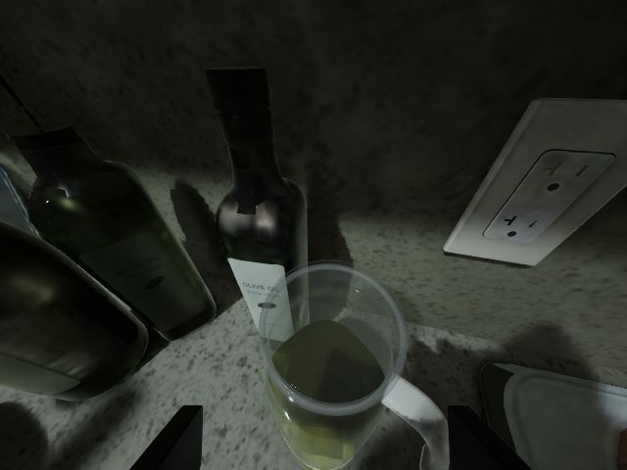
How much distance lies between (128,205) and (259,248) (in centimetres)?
11.7

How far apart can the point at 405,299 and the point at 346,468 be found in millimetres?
169

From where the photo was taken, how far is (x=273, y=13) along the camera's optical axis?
0.380ft

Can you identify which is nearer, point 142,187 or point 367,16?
point 367,16

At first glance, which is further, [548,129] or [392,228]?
[392,228]

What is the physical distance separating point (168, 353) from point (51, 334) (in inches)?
4.52

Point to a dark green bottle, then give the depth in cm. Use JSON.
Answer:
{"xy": [69, 180], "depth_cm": 13.9}

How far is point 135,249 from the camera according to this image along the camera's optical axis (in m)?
0.174

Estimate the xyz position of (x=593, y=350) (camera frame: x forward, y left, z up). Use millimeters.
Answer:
(224, -308, -127)

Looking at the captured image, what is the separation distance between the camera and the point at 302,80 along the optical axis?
0.133 metres

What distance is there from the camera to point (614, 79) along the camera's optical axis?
0.100 meters

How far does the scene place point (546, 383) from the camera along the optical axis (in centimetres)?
22.0

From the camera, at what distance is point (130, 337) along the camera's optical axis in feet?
0.764

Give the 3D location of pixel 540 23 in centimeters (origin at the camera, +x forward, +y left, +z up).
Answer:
(9.5, -10.6, 9.9)

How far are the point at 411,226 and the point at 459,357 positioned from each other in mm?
191

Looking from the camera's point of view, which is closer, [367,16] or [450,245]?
[367,16]

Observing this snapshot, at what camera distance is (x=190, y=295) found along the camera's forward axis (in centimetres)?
23.6

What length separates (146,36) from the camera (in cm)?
13.9

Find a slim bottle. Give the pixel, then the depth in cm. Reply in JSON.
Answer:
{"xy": [265, 231], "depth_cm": 11.7}
